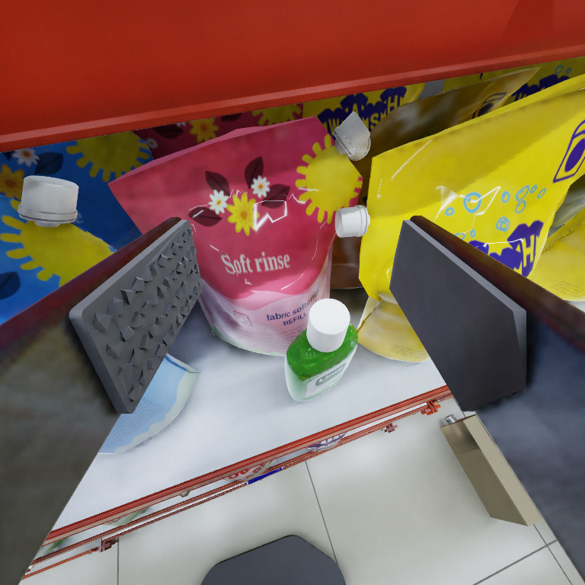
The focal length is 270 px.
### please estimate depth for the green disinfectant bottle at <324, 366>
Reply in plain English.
In camera coordinates, the green disinfectant bottle at <324, 366> has a depth of 22.6 centimeters.

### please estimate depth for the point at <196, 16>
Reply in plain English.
In camera coordinates, the point at <196, 16> has a depth of 8.2 centimeters.

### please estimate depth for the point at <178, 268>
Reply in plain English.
In camera coordinates, the point at <178, 268> has a depth of 7.4 centimeters.

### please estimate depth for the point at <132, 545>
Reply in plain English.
In camera coordinates, the point at <132, 545> has a depth of 79.6 centimeters.

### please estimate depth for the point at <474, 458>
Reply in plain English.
In camera coordinates, the point at <474, 458> has a depth of 82.0 centimeters.

